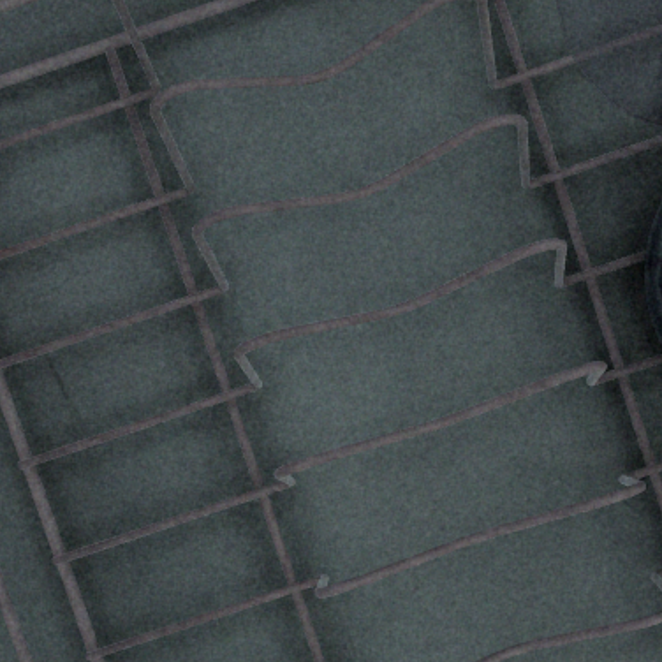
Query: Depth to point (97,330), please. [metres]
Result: Close to 0.283 m.
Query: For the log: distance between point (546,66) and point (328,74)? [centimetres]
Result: Close to 7.5 cm.
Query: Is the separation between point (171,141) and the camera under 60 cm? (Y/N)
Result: Y.
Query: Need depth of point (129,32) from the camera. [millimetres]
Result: The depth is 249 mm.
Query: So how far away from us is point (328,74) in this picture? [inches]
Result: That's 9.3 in.
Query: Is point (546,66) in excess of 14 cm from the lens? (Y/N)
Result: Y.
